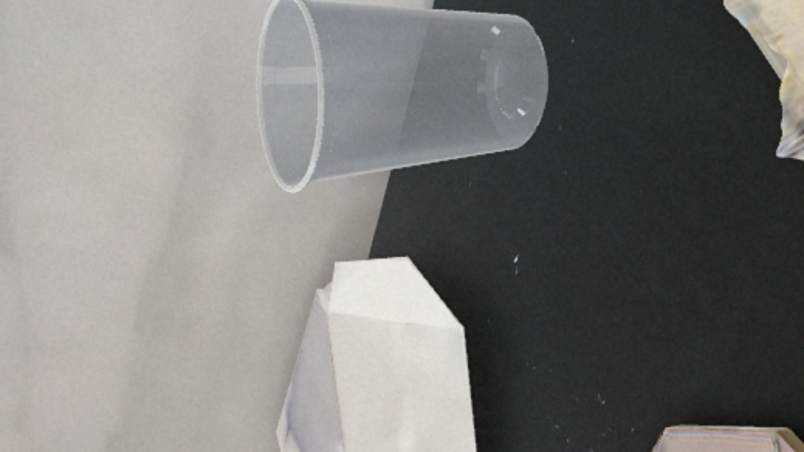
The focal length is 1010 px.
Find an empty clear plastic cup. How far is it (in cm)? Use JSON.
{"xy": [460, 76], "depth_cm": 41.8}
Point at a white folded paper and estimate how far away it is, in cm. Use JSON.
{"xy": [422, 364], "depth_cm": 53.7}
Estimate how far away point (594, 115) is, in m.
0.414
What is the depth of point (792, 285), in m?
0.324
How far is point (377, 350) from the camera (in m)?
0.585
